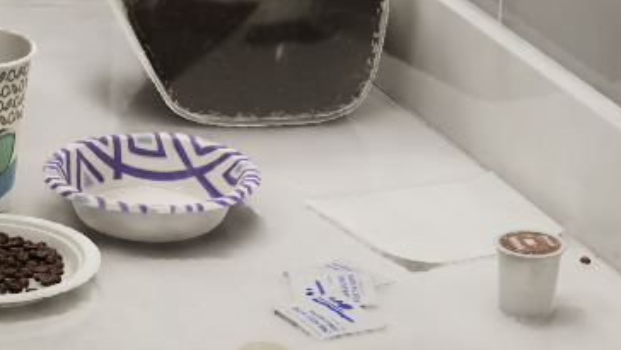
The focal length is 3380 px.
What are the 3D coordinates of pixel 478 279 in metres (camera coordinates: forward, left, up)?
(2.294, -0.114, -0.071)

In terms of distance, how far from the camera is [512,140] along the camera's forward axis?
8.002ft

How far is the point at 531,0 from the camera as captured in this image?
2430mm

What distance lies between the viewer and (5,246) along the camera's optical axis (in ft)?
7.45

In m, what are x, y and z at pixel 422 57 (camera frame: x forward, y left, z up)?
(2.563, -0.085, 0.089)

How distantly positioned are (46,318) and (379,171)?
0.37m

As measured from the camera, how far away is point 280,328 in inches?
86.59

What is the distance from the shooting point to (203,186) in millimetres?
2397

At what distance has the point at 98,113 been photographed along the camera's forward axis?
2554mm

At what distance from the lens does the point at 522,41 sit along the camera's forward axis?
8.016 ft

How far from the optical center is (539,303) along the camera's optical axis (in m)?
2.23

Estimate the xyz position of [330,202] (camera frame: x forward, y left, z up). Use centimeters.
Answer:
(240.4, -1.4, -1.9)

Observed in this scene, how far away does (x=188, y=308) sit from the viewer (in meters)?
2.22

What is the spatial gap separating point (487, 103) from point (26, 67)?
0.35 m
